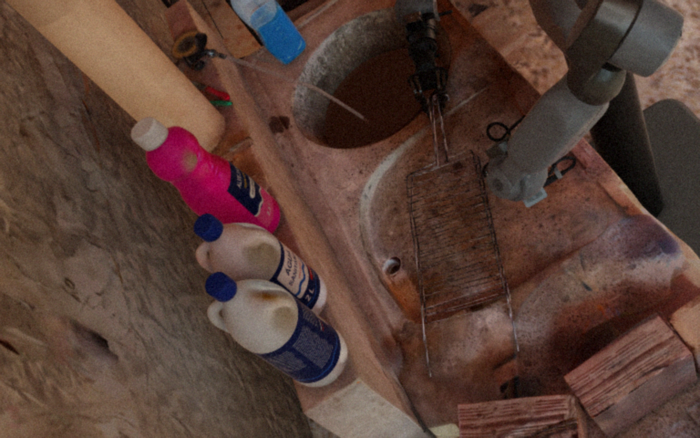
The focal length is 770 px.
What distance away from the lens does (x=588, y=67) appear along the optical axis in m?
0.977

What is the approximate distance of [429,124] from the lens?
5.764ft

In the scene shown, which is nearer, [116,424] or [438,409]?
[438,409]

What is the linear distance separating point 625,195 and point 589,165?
0.337ft

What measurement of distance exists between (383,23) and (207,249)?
111.7cm

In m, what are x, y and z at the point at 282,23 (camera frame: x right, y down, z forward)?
(-0.176, -0.507, 1.989)

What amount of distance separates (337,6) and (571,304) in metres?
1.114

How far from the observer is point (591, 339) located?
4.429ft

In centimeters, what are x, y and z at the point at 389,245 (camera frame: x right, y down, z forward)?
(8.8, 5.9, 169.5)

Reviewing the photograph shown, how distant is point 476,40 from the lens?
1823mm

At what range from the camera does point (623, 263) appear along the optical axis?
54.83 inches

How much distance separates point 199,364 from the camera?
208.0 cm

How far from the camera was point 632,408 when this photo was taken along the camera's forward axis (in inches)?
47.24

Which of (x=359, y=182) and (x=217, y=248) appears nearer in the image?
(x=217, y=248)

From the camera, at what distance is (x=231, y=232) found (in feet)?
3.696

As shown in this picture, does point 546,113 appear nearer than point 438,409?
Yes

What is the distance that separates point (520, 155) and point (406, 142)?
61.5cm
